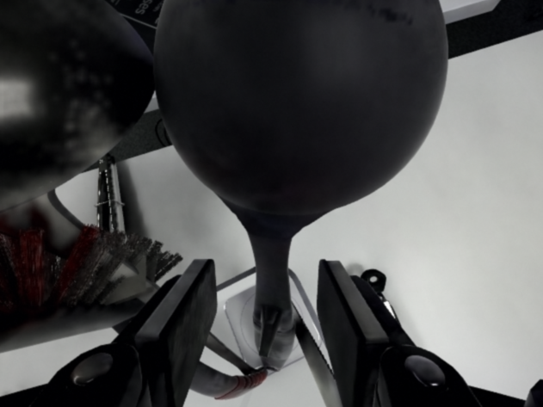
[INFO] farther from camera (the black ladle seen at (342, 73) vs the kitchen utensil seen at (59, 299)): the kitchen utensil
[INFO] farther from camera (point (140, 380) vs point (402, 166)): point (402, 166)
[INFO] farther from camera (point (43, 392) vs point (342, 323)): point (342, 323)
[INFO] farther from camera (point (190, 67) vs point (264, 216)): point (264, 216)
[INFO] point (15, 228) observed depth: 59 mm
